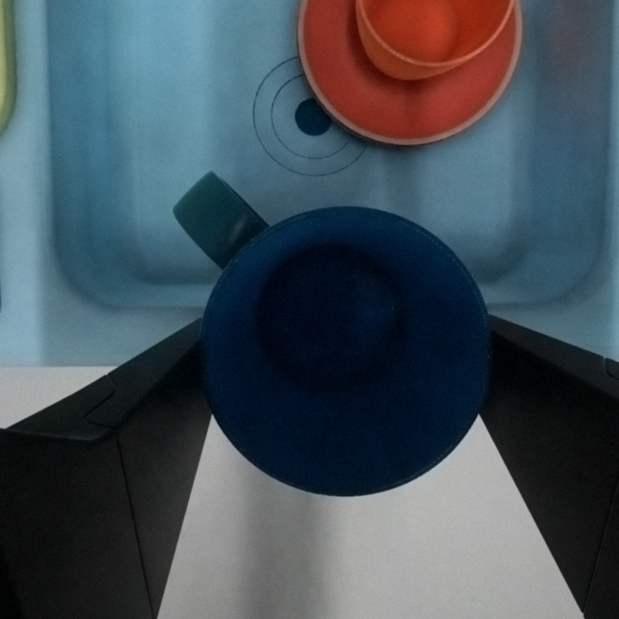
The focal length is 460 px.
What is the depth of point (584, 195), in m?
0.175
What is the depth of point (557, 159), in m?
0.191
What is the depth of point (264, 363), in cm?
12.5
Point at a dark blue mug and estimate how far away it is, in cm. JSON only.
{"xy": [389, 347], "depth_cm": 12.9}
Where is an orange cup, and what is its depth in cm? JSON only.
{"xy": [408, 15], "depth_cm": 20.5}
